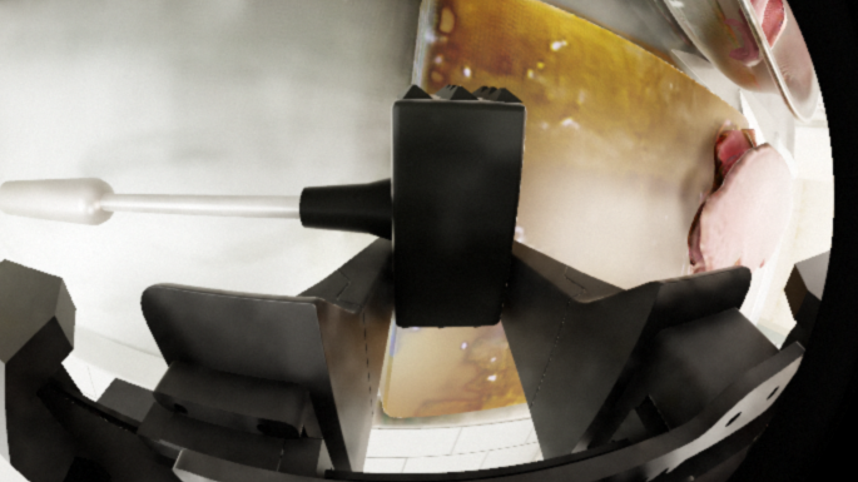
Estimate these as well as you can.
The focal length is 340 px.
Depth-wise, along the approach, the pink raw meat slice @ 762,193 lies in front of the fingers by 58 millimetres.
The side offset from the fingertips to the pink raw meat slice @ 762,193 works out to 279 millimetres to the right.
